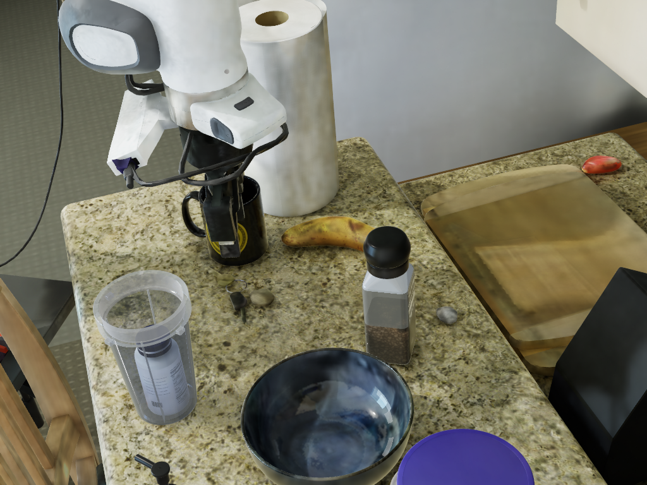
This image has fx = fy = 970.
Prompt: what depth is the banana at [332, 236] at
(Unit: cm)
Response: 133.1

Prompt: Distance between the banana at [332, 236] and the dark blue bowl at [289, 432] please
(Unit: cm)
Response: 34.1

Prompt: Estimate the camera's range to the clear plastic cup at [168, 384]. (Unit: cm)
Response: 106.4

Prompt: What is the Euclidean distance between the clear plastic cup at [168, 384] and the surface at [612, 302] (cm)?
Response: 51.2

